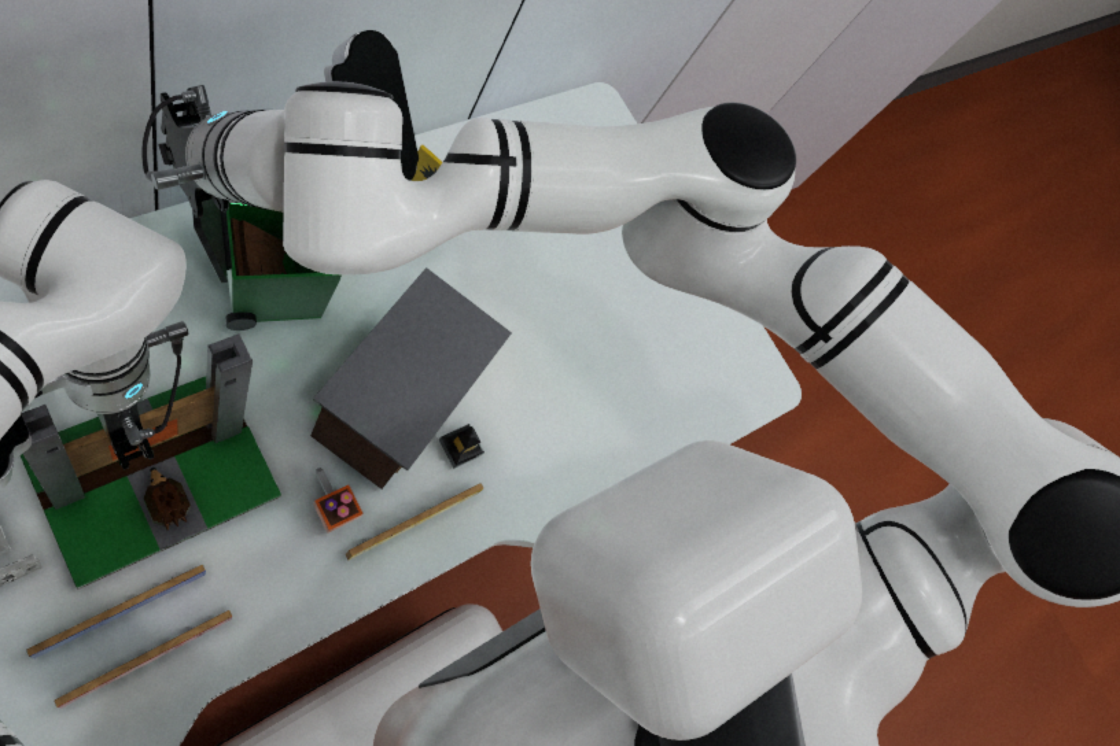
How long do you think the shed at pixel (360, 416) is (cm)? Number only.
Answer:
20.1
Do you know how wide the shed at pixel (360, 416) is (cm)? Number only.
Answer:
10.5
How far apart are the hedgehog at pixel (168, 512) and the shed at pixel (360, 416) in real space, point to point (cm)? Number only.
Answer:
19.2
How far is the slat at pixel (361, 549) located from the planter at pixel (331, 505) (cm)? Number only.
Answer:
5.2
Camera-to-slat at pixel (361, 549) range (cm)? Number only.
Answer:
88.1
